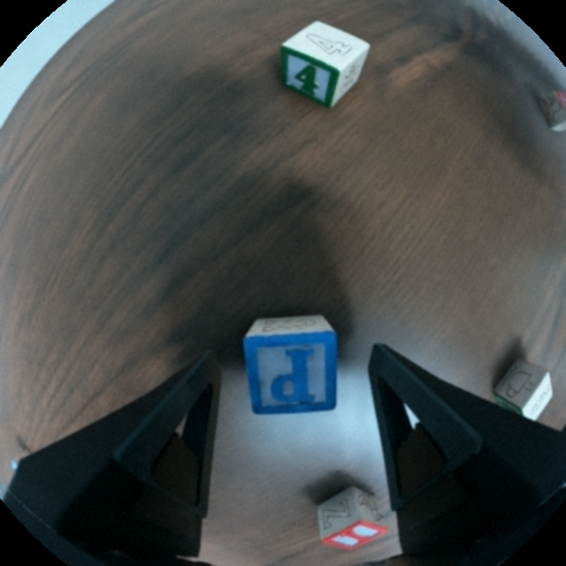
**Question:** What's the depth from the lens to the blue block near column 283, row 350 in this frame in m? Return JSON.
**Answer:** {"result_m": 0.078}

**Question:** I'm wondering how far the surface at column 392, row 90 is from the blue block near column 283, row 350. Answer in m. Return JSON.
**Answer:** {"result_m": 0.147}

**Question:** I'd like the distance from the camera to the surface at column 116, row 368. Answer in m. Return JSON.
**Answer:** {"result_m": 0.111}

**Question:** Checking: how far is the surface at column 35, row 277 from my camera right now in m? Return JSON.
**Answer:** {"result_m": 0.109}

